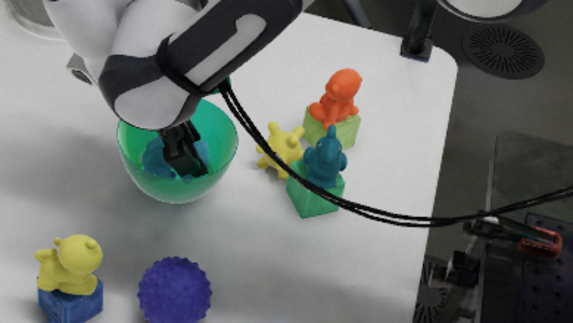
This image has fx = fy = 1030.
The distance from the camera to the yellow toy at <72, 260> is 1.07 m.
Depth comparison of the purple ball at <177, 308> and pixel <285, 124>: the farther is pixel <285, 124>.
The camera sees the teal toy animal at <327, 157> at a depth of 1.24 m.
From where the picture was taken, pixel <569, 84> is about 2.61 m away.
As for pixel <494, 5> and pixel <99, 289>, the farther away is pixel <99, 289>.
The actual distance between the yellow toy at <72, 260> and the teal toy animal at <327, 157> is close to 0.34 m.
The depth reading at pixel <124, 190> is 1.31 m.
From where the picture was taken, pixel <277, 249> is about 1.28 m away.
